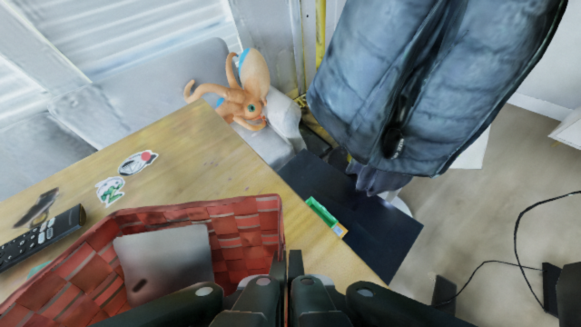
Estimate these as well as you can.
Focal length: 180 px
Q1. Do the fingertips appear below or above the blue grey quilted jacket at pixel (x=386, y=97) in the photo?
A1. below

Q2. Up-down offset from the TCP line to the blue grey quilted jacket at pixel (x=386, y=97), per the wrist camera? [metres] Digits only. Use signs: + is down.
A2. -0.204

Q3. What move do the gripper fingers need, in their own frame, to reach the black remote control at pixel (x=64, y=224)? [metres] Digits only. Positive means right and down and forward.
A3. [-0.284, -0.001, 0.124]

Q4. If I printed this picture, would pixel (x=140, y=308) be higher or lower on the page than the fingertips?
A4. lower

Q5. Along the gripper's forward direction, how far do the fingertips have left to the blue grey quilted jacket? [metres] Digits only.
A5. 0.188

